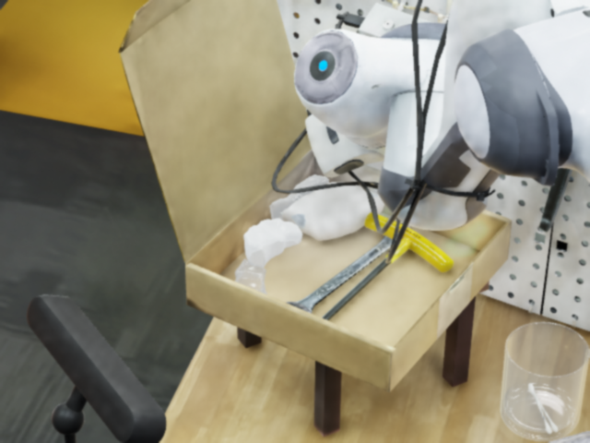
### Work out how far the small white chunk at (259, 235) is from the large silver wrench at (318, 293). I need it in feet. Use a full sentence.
distance from the small white chunk at (259, 235) to the large silver wrench at (318, 293) is roughly 0.3 ft

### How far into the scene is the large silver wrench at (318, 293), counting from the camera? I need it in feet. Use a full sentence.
The large silver wrench at (318, 293) appears at a camera distance of 6.2 ft.

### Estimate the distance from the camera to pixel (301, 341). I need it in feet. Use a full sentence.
The distance from the camera to pixel (301, 341) is 6.0 ft.

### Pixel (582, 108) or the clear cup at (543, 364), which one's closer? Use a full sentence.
The nearer to the camera, of the clear cup at (543, 364) and pixel (582, 108), is pixel (582, 108).

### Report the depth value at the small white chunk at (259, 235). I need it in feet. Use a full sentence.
The image puts the small white chunk at (259, 235) at a depth of 6.3 ft.

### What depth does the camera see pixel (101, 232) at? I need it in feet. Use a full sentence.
From the lens, pixel (101, 232) is about 11.3 ft away.

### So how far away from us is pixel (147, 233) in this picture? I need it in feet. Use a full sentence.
The z-distance from the camera to pixel (147, 233) is 11.3 ft.

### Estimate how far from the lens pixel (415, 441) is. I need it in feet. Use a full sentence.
From the lens, pixel (415, 441) is about 6.4 ft away.

